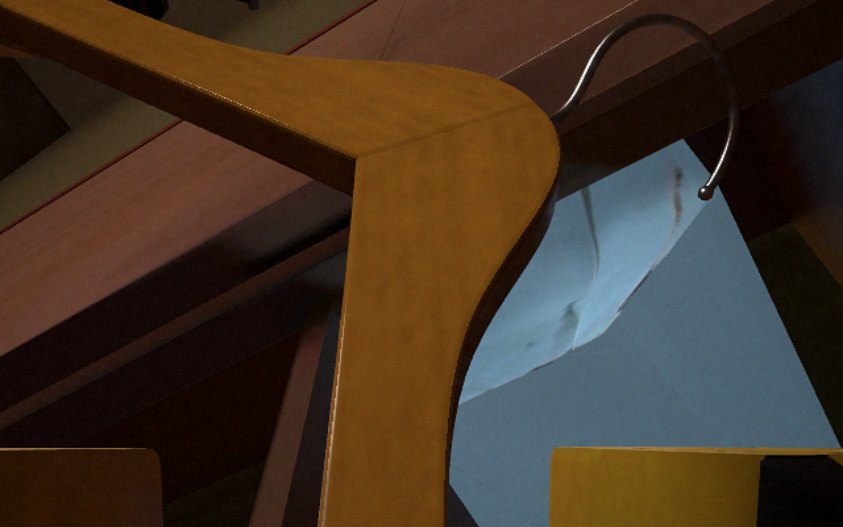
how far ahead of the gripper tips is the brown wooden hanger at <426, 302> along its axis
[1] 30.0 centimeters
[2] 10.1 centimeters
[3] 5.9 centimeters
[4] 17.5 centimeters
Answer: 3
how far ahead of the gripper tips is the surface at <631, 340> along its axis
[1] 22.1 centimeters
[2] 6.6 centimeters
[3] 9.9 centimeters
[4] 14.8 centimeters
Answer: 1
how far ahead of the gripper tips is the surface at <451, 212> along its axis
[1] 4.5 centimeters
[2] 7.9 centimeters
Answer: 2
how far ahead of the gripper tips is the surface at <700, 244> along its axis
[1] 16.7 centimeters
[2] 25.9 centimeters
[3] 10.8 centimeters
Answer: 2
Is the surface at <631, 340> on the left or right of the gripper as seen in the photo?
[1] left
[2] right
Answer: 2
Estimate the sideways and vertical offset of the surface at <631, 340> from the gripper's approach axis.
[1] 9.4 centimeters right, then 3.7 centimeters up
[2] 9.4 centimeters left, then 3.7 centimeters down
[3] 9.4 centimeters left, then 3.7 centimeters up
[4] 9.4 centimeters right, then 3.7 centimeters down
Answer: 4
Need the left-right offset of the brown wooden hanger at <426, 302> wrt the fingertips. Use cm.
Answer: 1.0 centimeters right
